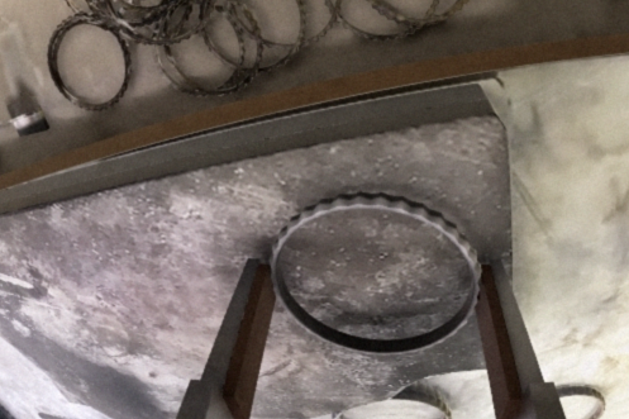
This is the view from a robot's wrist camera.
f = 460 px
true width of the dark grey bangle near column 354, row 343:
6.0 cm
